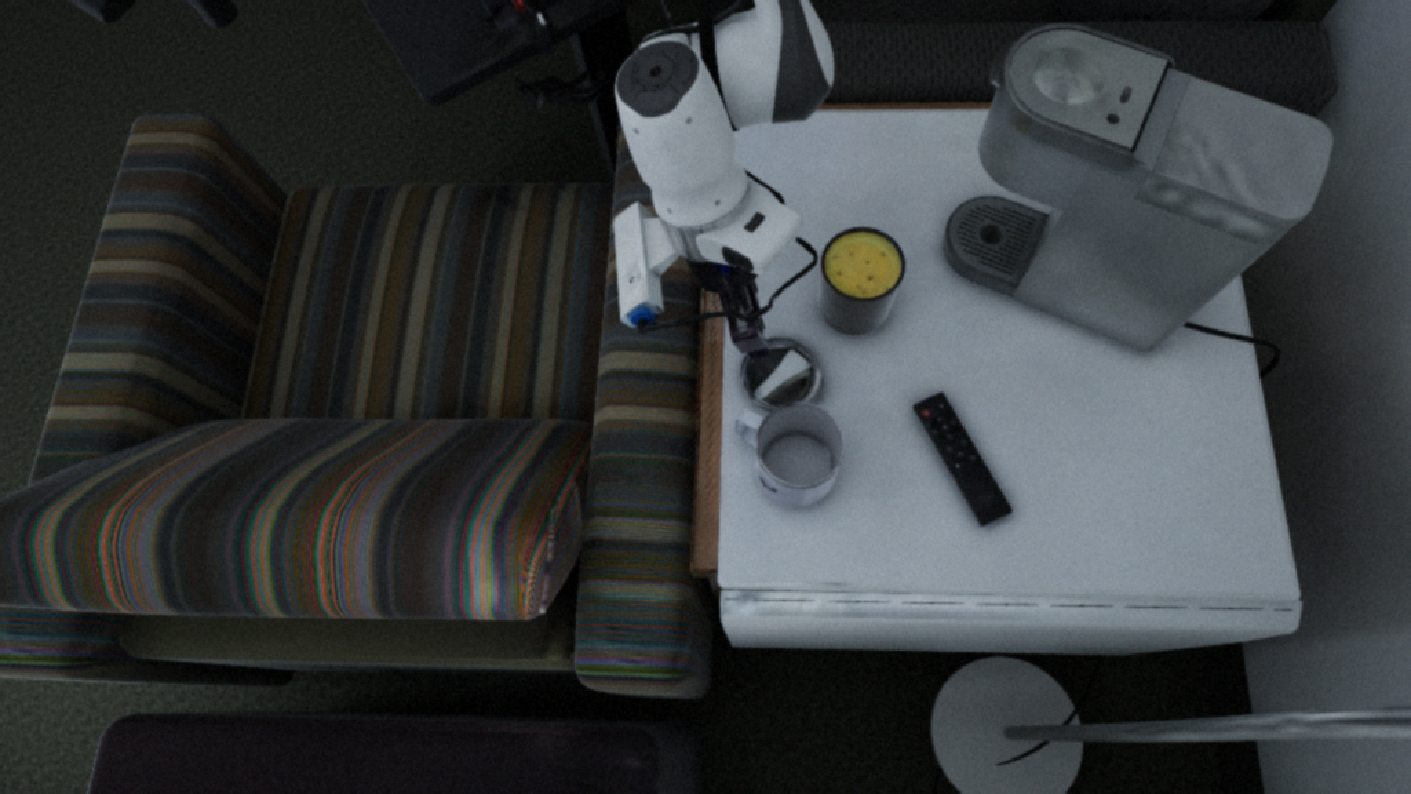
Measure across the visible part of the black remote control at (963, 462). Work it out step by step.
Physical size ≈ 15.1 cm
Edges: (927, 398), (996, 519)
Size in pixels = √((996 - 927)² + (519 - 398)²) = 139 px
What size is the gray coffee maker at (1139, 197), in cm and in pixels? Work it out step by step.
Physical size ≈ 26.9 cm
Edges: (981, 132), (1266, 249)
Size in pixels = √((1266 - 981)² + (249 - 132)²) = 308 px
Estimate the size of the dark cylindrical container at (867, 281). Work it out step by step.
Physical size ≈ 12.5 cm
Edges: (857, 334), (866, 227)
Size in pixels = √((866 - 857)² + (334 - 227)²) = 107 px
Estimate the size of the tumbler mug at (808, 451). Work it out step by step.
Physical size ≈ 9.0 cm
Edges: (756, 460), (844, 446)
Size in pixels = √((844 - 756)² + (460 - 446)²) = 89 px
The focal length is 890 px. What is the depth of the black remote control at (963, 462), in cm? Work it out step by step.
Distance = focal length × physical size / size in pixels = 890 × 15.1 / 139 = 96.7 cm
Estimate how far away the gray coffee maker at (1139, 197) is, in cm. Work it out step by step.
Distance = focal length × physical size / size in pixels = 890 × 26.9 / 308 = 77.7 cm
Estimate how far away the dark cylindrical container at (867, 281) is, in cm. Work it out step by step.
Distance = focal length × physical size / size in pixels = 890 × 12.5 / 107 = 104.0 cm
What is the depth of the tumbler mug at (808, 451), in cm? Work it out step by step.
Distance = focal length × physical size / size in pixels = 890 × 9.0 / 89 = 90.0 cm
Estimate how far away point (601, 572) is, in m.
1.013
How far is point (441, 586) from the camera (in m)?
0.915
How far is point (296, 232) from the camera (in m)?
1.427
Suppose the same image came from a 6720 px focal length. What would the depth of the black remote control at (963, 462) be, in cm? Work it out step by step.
Distance = focal length × physical size / size in pixels = 6720 × 15.1 / 139 = 730.0 cm
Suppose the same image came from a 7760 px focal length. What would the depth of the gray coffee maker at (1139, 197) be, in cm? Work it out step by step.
Distance = focal length × physical size / size in pixels = 7760 × 26.9 / 308 = 677.7 cm
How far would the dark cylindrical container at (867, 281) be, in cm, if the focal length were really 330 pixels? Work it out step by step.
Distance = focal length × physical size / size in pixels = 330 × 12.5 / 107 = 38.6 cm
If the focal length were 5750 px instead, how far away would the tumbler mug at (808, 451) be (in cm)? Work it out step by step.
Distance = focal length × physical size / size in pixels = 5750 × 9.0 / 89 = 581.5 cm
